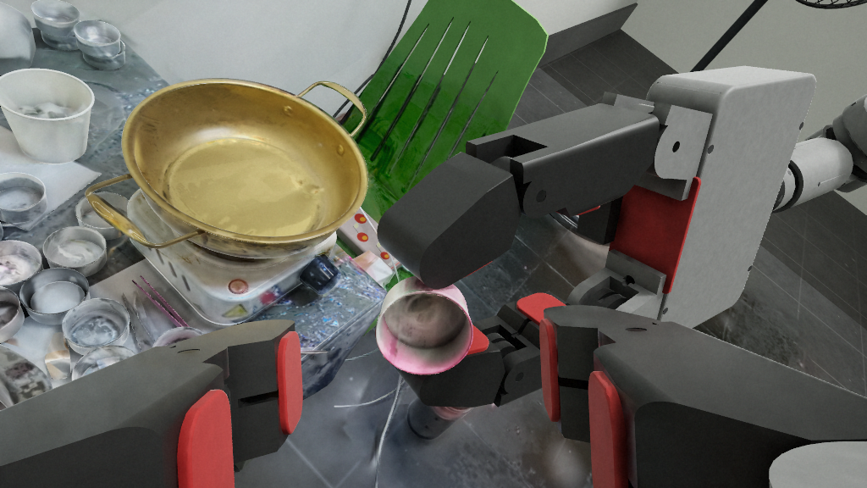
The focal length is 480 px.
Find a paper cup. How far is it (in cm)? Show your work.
Pixel: (28, 97)
Endpoints: (47, 69), (47, 162)
Span in pixels = 162 - 69 = 93 px
Real span ~ 8.4 cm
Distance = focal length * real span / span in pixels = 480 * 8.4 / 93 = 43.4 cm
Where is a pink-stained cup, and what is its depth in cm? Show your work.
Pixel: (426, 335)
Endpoints: (378, 317), (473, 337)
Span in pixels = sqrt((473 - 378)**2 + (337 - 317)**2) = 97 px
Real span ~ 4.4 cm
Distance = focal length * real span / span in pixels = 480 * 4.4 / 97 = 21.8 cm
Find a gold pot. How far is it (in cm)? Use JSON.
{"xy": [270, 196], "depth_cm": 44.8}
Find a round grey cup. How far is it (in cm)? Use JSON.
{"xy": [46, 276], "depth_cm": 37.7}
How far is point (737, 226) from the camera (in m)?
0.33
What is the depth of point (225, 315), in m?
0.40
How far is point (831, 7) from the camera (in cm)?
114.9
